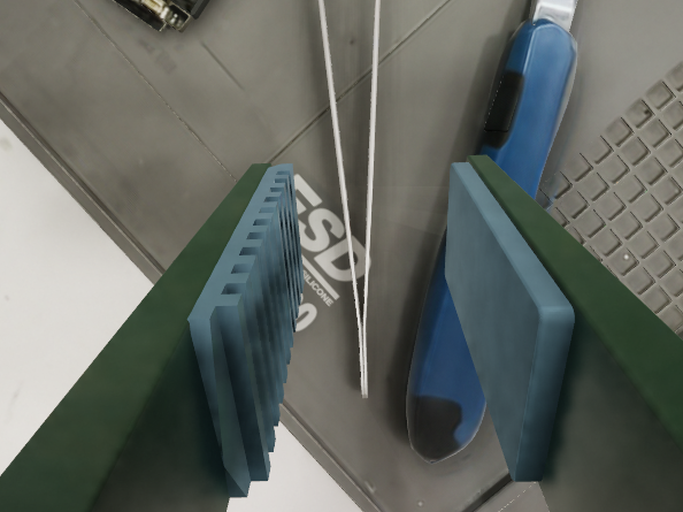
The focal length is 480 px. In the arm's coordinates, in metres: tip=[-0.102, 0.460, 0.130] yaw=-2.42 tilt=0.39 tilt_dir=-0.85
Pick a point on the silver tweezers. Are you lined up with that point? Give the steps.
Silver tweezers: pixel (332, 98)
Where the gripper would land: (367, 218)
Error right in the image ≈ -0.009 m
Error up in the image ≈ 0.036 m
Image right, in the arm's axes = (cos(yaw), sin(yaw)) = (cos(-2.42), sin(-2.42)) = (-0.751, -0.661)
Image up, in the arm's axes = (-sin(yaw), cos(yaw)) = (0.661, -0.751)
Move = error right * image right + error up * image up = -0.009 * (-0.751, -0.661) + 0.036 * (0.661, -0.751) = (0.031, -0.021) m
New position = tip + move = (-0.102, 0.460) + (0.031, -0.021) = (-0.071, 0.439) m
Length of the move = sqrt(0.031^2 + (-0.021)^2) = 0.037 m
Lined up (within 0.02 m)? 0.037 >= 0.02, so no
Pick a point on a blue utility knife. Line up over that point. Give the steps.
Blue utility knife: pixel (539, 78)
Where the gripper would land: (367, 218)
Error right in the image ≈ 0.048 m
Error up in the image ≈ 0.036 m
Image right, in the arm's axes = (cos(yaw), sin(yaw)) = (cos(-2.42), sin(-2.42)) = (-0.751, -0.661)
Image up, in the arm's axes = (-sin(yaw), cos(yaw)) = (0.661, -0.751)
Move = error right * image right + error up * image up = 0.048 * (-0.751, -0.661) + 0.036 * (0.661, -0.751) = (-0.012, -0.059) m
New position = tip + move = (-0.102, 0.460) + (-0.012, -0.059) = (-0.114, 0.401) m
Length of the move = sqrt((-0.012)^2 + (-0.059)^2) = 0.060 m
Lined up to begin with (within 0.02 m)? 0.060 >= 0.02, so no
